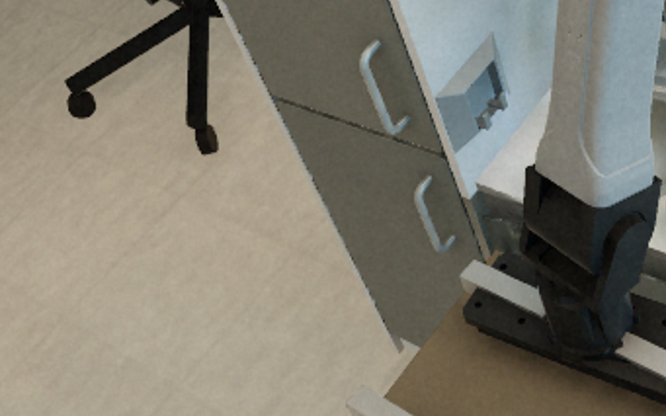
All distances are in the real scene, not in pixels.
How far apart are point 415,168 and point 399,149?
0.095ft

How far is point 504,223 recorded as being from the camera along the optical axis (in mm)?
1153

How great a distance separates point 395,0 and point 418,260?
465 millimetres

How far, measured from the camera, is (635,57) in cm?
64.5

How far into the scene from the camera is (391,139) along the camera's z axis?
1164mm

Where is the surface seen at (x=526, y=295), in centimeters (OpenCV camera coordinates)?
(15.0, 6.8, 83.7)

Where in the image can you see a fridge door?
(409, 215)

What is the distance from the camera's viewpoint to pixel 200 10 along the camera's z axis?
7.315ft

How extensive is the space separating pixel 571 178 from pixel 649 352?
160 millimetres

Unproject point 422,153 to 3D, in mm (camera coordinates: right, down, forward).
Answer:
(95, -58, 1139)

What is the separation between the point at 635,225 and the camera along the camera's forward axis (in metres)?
0.70

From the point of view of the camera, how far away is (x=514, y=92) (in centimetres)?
114.8

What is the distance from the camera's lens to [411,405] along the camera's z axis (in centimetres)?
86.4

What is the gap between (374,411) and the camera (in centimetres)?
80.7
